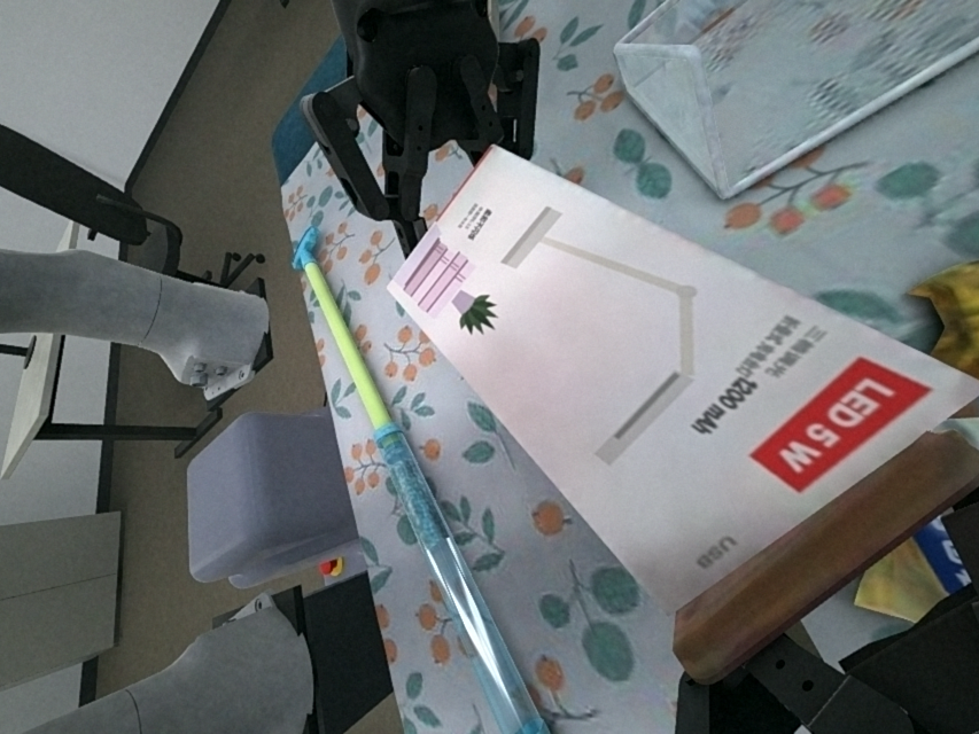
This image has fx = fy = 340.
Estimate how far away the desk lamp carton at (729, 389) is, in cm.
11.0
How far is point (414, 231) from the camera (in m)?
0.209
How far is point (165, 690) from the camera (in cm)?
31.2
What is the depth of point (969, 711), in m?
0.054
